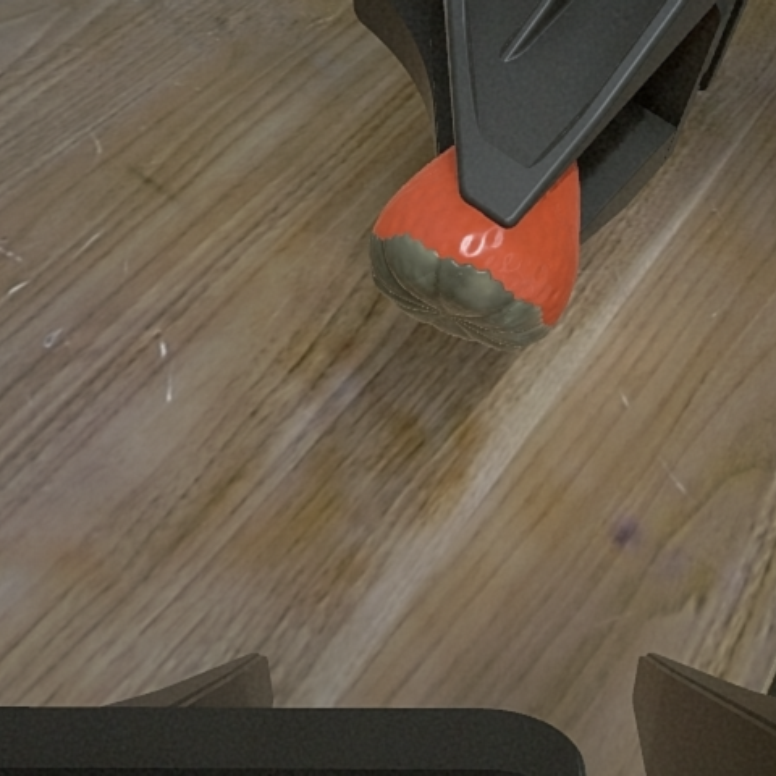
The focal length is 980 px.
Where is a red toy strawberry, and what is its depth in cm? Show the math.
Pixel: (434, 285)
Endpoints: (372, 234), (578, 261)
Span in the image = sqrt((578 - 372)**2 + (261 - 234)**2) = 208 px
Actual span ~ 4.1 cm
Distance = focal length * actual span / span in the image = 980 * 4.1 / 208 = 19.3 cm
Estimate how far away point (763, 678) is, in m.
0.309
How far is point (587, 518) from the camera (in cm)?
32.8
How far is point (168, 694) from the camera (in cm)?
11.9
